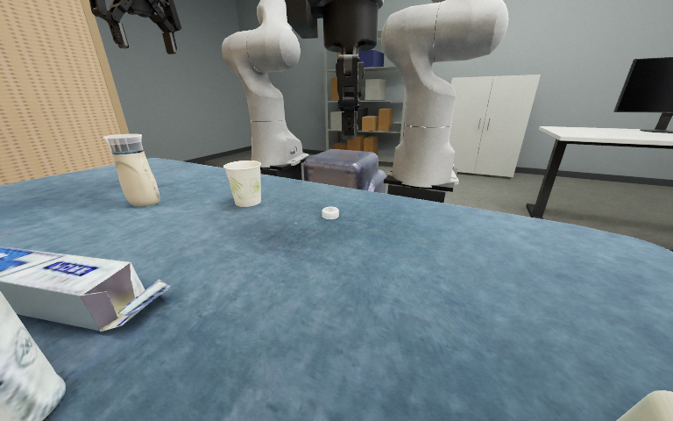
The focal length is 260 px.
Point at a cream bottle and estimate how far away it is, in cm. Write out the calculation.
Pixel: (146, 194)
Endpoints: (130, 154), (144, 206)
Size in the image = sqrt((144 - 130)^2 + (206 - 154)^2) = 54 px
Real size: about 10.7 cm
Depth = focal length * real size / size in the image = 260 * 10.7 / 54 = 51.5 cm
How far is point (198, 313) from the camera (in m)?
0.276
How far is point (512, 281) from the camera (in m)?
0.318
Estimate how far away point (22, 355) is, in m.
0.174
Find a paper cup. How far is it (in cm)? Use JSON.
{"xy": [243, 189], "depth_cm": 52.5}
